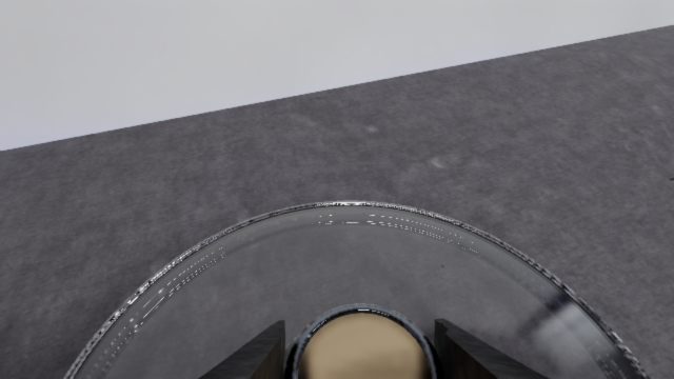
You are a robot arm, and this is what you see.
How far away does the spot at 503,139 sit from the point where this was shot? Reply in plain English.
Answer: From where the picture was taken, the spot at 503,139 is about 368 millimetres away.
From where the camera sits, does the spot at 579,287 lie nearer than the spot at 284,122?
Answer: Yes
Am I right that the spot at 507,52 is closer to the camera than the spot at 546,148, or not?
Answer: No
What is the depth value of the spot at 13,291? Reply in plain English.
Answer: From the look of it, the spot at 13,291 is 255 millimetres from the camera.
What depth does the camera see the spot at 549,164 at? Reply in plain English.
Answer: Looking through the camera, the spot at 549,164 is about 342 millimetres away.
How distant is the spot at 13,291 from the spot at 549,164? Reply in plain English.
Answer: Going straight from the spot at 549,164 to the spot at 13,291 covers 408 millimetres.
Compute the norm of the vector from the spot at 284,122 to the spot at 503,139. Reply in plain English.
Answer: The spot at 503,139 lies at a distance from the spot at 284,122 of about 207 millimetres.
Distance, the spot at 507,52 to the spot at 546,148? Reply in plain English.
Answer: The actual distance between the spot at 507,52 and the spot at 546,148 is close to 197 millimetres.
